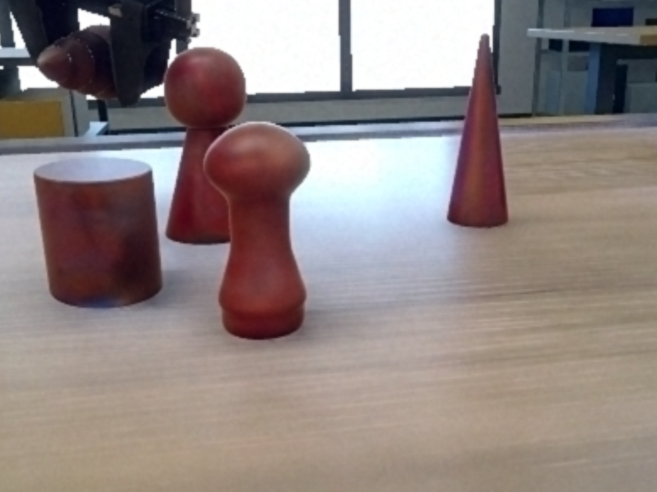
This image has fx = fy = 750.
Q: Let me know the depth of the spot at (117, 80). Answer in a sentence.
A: From the viewpoint of this photo, the spot at (117, 80) is 12.9 in away.
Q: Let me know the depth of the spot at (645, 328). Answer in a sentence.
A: From the viewpoint of this photo, the spot at (645, 328) is 8.1 in away.
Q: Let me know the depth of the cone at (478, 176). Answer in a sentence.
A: From the viewpoint of this photo, the cone at (478, 176) is 11.7 in away.
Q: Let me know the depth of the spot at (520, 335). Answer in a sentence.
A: From the viewpoint of this photo, the spot at (520, 335) is 8.0 in away.
